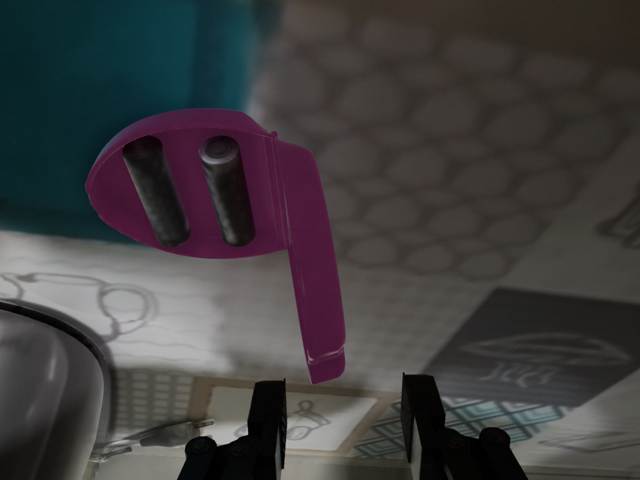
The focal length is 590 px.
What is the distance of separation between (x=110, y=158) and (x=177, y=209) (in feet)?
0.096

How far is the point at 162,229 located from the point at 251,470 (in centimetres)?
10.8

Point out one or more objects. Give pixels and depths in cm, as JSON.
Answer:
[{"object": "battery", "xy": [231, 223], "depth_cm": 21.7}]

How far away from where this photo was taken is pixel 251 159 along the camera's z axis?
210mm

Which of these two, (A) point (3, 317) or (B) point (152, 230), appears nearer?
(B) point (152, 230)

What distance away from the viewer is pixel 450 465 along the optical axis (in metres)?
0.137

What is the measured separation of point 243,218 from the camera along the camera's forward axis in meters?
0.217

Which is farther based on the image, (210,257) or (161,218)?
(210,257)

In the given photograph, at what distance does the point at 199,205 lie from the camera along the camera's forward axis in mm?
230

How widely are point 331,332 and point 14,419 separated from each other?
0.619 feet

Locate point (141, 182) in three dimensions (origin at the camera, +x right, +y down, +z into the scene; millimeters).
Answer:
(-60, -19, 199)

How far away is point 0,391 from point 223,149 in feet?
0.555

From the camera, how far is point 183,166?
0.698ft

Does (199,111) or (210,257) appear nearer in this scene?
(199,111)

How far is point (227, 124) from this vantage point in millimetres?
185

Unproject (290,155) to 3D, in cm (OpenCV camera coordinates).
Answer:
(-0.9, -2.5, 17.7)

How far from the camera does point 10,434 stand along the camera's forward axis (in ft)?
0.886

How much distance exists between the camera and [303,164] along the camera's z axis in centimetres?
17.4
